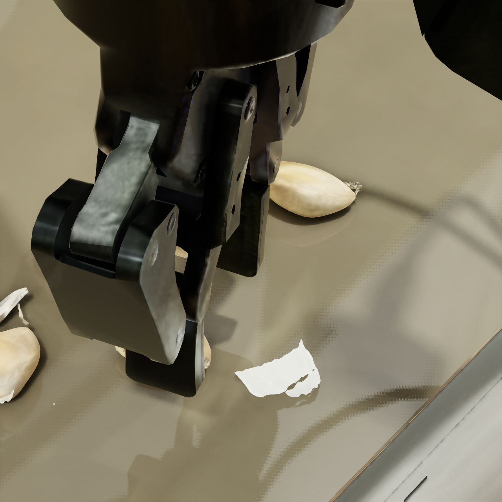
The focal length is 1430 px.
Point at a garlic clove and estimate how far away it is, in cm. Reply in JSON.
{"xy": [301, 179], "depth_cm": 48.0}
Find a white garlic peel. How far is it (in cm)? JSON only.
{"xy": [301, 362], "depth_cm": 43.9}
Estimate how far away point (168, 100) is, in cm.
31.3
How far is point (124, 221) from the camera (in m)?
0.31
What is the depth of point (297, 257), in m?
0.48
